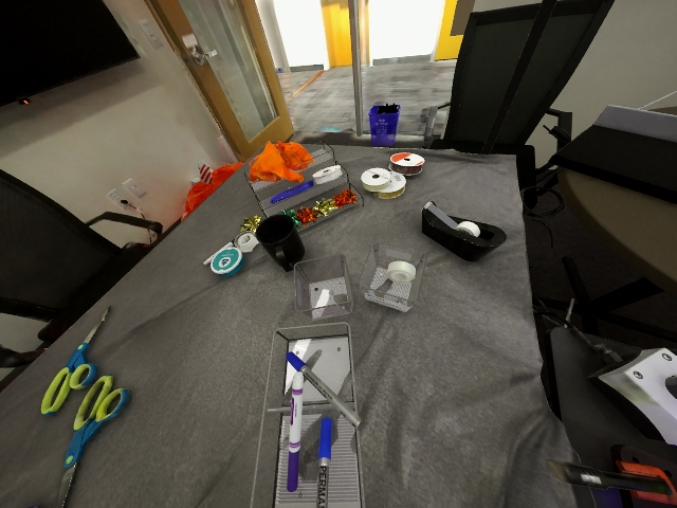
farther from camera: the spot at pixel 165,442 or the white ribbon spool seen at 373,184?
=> The white ribbon spool seen at 373,184 lies farther out.
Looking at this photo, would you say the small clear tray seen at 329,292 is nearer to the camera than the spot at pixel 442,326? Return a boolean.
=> false
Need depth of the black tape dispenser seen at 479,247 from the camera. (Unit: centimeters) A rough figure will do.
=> Roughly 37cm.
